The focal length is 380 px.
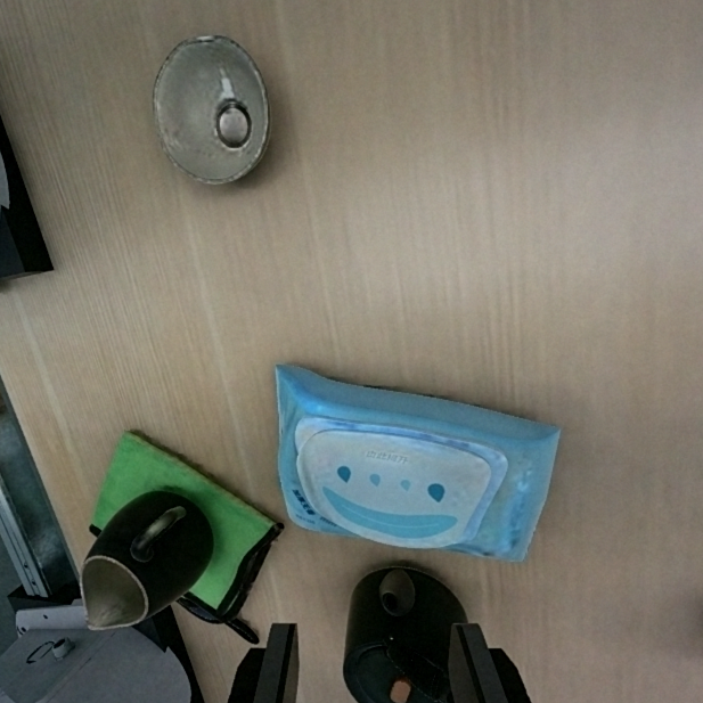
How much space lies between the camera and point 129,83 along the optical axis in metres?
0.257

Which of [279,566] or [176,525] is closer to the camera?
[176,525]

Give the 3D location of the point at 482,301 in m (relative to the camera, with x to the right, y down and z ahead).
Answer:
(0.081, -0.031, 0.236)

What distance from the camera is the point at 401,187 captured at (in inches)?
9.08

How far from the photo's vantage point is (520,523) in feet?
0.694

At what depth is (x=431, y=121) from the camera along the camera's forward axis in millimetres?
218

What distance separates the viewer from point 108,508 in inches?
14.11

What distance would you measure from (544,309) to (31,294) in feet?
1.326

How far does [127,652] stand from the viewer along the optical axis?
36.3cm

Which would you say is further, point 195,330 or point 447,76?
point 195,330

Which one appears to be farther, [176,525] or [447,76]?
[176,525]

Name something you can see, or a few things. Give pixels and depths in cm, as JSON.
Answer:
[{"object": "black kettle", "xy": [431, 609], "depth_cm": 26.5}, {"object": "pitcher", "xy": [128, 560], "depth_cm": 26.8}, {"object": "small bowl", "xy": [210, 89], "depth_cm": 23.0}]

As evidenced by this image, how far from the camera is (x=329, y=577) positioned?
0.327m

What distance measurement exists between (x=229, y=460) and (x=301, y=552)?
10.1 cm

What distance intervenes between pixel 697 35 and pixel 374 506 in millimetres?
284

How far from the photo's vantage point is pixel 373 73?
0.219 m

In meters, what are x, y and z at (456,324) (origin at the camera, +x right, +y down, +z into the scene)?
(0.067, -0.017, 0.244)

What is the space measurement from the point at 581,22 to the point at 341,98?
0.412 ft
